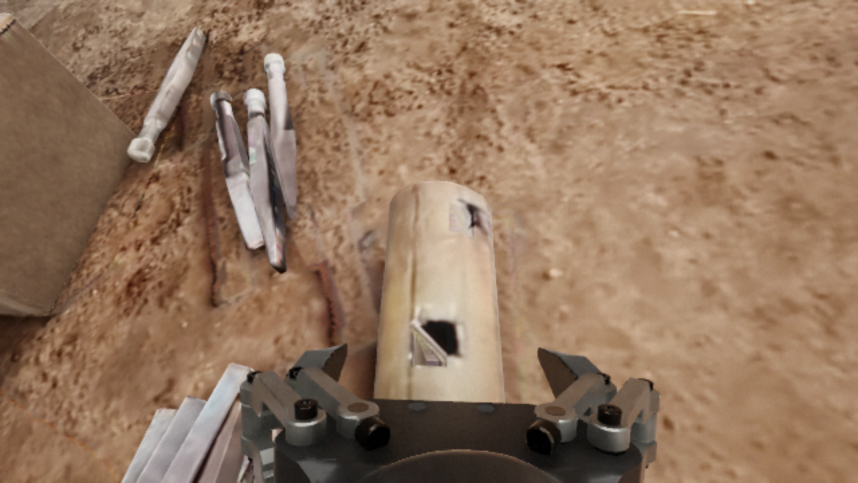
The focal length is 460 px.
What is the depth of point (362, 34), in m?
0.475
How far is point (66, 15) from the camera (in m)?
0.679
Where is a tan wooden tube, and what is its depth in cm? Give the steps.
Location: (443, 256)
Opposite edges: (382, 291), (497, 291)
Size in the image = 497 - 382 = 115 px
True size ≈ 6.0 cm
Distance = focal length × true size / size in the image = 460 × 6.0 / 115 = 24.0 cm
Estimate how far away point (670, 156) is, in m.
0.304
